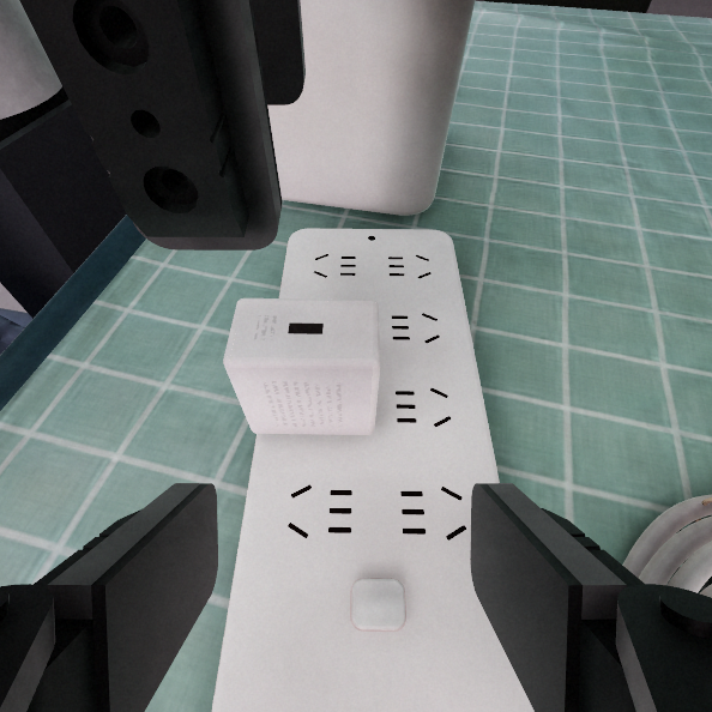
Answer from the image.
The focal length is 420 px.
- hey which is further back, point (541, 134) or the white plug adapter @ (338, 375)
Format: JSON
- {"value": "point (541, 134)"}
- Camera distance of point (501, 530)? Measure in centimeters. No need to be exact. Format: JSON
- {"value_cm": 7}
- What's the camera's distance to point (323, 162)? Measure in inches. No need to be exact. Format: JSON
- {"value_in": 11}
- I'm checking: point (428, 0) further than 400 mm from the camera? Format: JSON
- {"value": false}
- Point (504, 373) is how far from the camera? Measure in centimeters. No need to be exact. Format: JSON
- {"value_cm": 21}
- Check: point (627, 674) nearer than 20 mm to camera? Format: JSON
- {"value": false}
